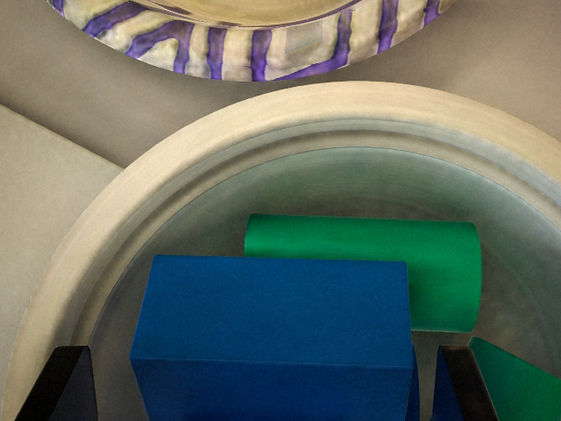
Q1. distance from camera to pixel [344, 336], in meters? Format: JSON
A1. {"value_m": 0.159}

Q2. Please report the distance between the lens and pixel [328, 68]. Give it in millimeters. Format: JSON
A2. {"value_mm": 192}

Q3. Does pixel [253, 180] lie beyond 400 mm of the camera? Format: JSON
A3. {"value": false}

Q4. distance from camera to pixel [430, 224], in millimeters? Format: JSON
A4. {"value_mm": 194}

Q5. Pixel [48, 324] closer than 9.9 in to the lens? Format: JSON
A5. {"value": true}

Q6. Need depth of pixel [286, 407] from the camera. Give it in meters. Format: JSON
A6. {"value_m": 0.167}

